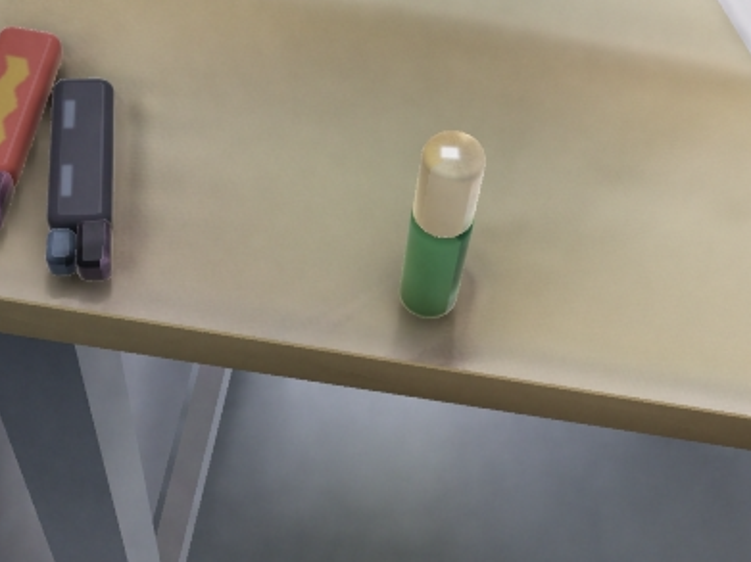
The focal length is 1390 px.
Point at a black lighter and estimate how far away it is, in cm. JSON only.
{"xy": [81, 102], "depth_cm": 48.1}
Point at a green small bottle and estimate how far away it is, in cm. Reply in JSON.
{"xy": [419, 290], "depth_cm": 45.5}
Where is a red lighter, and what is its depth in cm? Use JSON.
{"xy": [6, 117], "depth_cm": 47.2}
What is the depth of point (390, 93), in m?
0.520
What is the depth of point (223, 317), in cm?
45.9
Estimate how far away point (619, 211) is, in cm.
50.7
